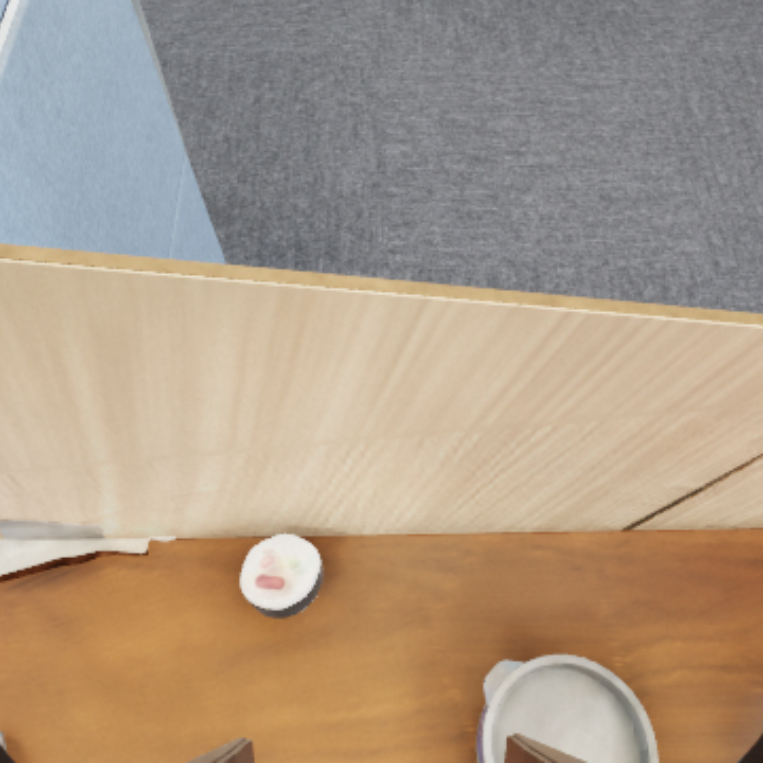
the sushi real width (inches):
1.4
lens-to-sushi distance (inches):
12.0
